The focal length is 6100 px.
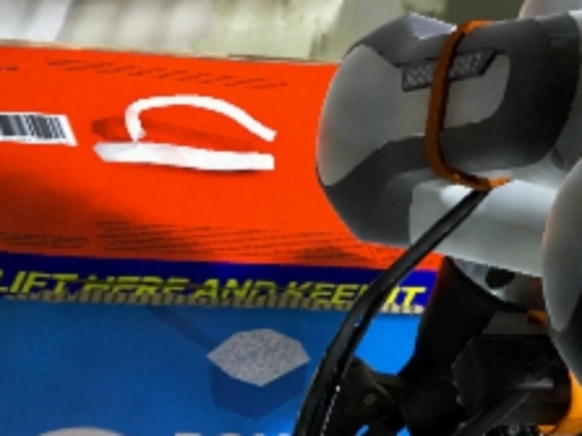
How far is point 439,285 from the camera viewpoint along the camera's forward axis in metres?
2.743

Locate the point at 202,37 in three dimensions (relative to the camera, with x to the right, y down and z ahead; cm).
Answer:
(-5.3, -10.7, 361.5)

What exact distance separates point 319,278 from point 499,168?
1.391ft

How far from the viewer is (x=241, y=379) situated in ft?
9.470

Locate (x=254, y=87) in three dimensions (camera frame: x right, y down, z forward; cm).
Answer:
(-1.8, -6.3, 296.5)

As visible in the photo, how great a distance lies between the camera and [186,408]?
2.884 metres

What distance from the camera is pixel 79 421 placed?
9.409ft

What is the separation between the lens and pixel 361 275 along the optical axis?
9.436ft

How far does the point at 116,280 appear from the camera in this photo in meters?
2.831

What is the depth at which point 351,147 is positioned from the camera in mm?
2572

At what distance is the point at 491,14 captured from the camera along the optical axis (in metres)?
3.759

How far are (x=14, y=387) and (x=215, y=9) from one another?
2.605ft

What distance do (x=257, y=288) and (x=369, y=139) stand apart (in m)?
0.310

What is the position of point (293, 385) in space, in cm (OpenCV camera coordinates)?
(0.1, 7.9, 289.9)

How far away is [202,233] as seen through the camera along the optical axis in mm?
2859
